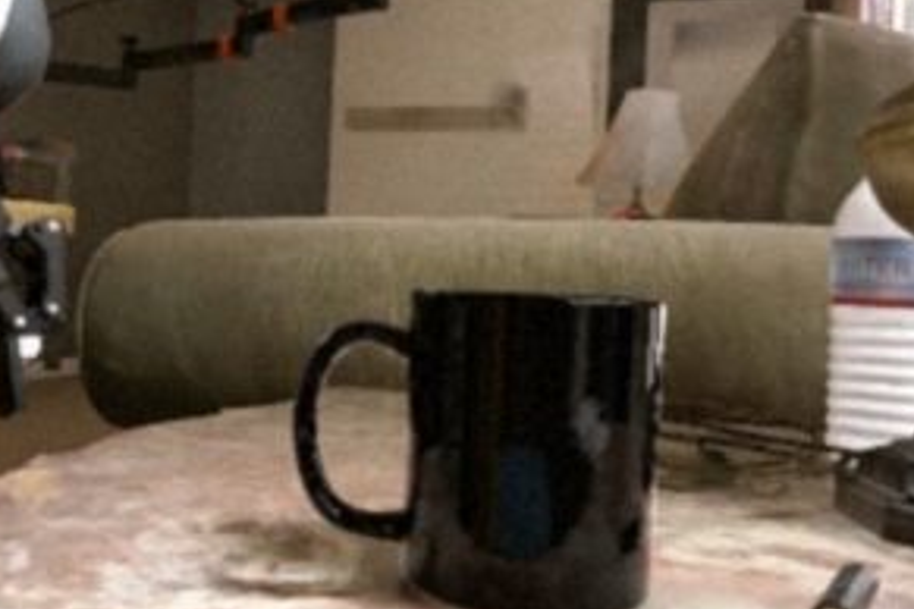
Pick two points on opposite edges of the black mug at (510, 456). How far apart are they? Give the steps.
True span ≈ 11.8 cm
Opposite edges: (292, 444), (656, 464)
Span in pixels = sqrt((656 - 292)^2 + (464 - 444)^2) = 365 px
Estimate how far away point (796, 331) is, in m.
0.695
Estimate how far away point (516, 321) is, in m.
0.271
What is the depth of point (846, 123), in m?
0.818
